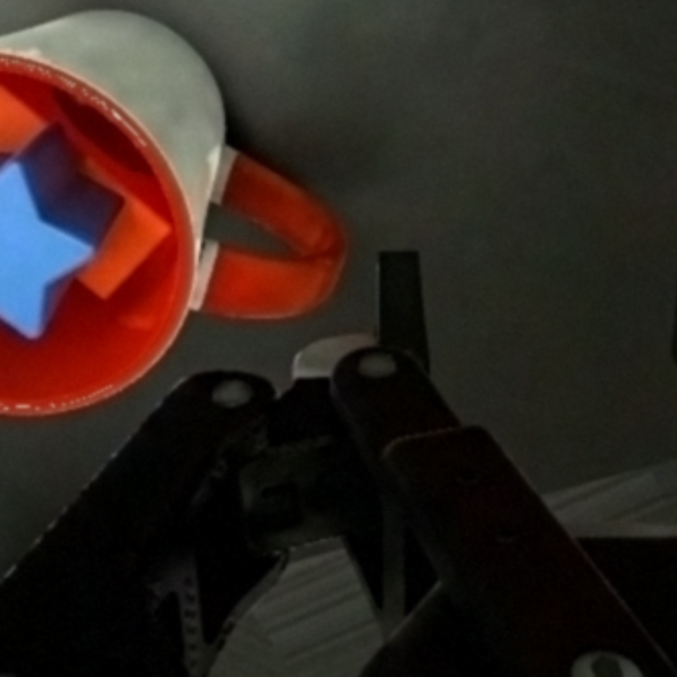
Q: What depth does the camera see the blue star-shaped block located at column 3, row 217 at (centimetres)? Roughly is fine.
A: 22 centimetres
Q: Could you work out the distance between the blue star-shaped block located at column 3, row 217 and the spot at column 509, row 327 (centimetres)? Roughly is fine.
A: 20 centimetres
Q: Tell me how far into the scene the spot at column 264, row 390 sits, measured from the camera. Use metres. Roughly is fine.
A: 0.12 metres
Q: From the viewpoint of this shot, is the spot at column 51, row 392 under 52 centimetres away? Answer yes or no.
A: yes
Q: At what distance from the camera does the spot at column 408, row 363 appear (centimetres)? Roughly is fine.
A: 13 centimetres
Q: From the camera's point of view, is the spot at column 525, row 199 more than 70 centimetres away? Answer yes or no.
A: no
